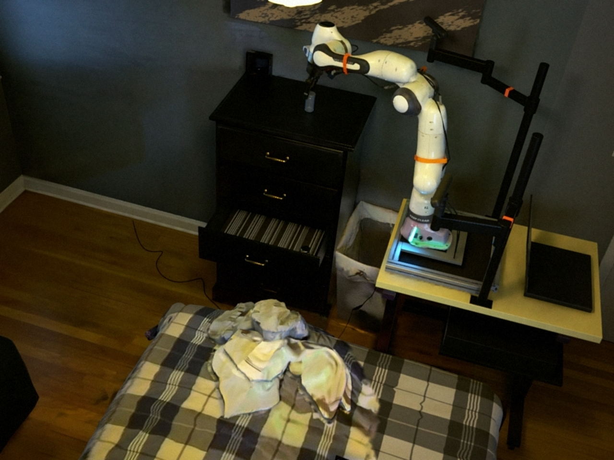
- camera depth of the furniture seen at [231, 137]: 3.21 meters
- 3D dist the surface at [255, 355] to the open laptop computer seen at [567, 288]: 1.31 meters
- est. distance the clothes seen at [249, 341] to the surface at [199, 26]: 1.64 meters
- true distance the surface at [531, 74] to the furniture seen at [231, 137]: 1.38 meters
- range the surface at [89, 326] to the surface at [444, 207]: 2.22 meters
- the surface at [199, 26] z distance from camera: 3.48 meters
